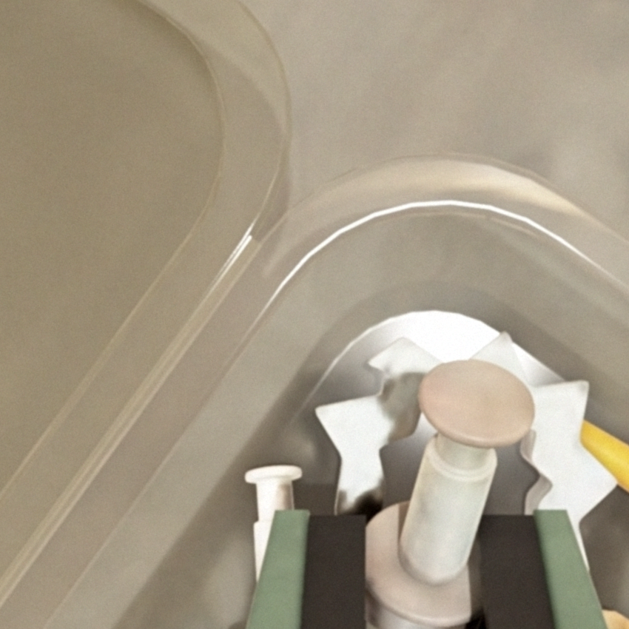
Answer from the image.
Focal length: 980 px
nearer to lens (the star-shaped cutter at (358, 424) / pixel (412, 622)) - Pixel (412, 622)
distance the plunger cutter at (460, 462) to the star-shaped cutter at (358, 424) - 5 cm
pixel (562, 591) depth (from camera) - 12 cm
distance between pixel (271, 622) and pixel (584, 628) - 4 cm
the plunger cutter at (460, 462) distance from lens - 11 cm
